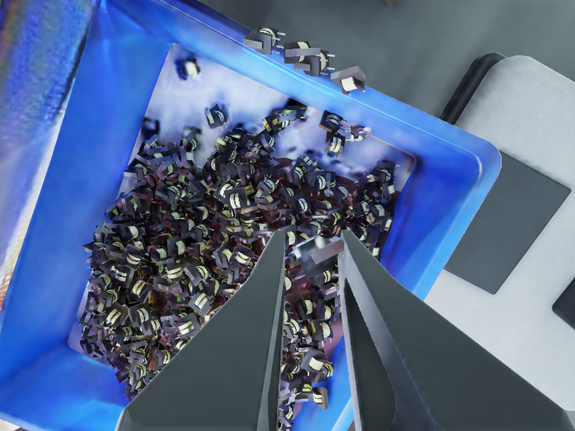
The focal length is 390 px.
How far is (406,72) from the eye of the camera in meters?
0.754

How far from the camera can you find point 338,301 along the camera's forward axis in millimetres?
281

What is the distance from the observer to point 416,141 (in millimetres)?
264

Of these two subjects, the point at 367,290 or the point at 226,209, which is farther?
the point at 226,209

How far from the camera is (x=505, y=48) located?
0.731 meters

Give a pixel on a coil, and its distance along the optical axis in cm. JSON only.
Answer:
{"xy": [311, 253], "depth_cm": 11.7}

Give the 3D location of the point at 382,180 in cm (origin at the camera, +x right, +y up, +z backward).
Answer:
(7.2, 2.6, -29.3)

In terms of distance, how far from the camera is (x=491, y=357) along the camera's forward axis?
0.211ft

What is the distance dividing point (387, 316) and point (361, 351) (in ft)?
0.118

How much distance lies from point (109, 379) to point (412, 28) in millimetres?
741

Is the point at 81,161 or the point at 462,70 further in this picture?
the point at 462,70

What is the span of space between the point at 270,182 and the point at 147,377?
0.668ft

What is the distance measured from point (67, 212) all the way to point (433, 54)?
2.288 ft

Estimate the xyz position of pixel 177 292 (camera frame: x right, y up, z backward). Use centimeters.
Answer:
(-8.7, -6.1, -31.1)

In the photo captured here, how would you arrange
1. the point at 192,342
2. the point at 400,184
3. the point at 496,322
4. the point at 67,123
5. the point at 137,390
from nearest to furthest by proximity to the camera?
the point at 192,342
the point at 67,123
the point at 400,184
the point at 137,390
the point at 496,322

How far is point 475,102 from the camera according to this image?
600mm

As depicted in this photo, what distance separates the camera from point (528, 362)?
671mm

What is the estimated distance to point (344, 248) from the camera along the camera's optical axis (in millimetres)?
114
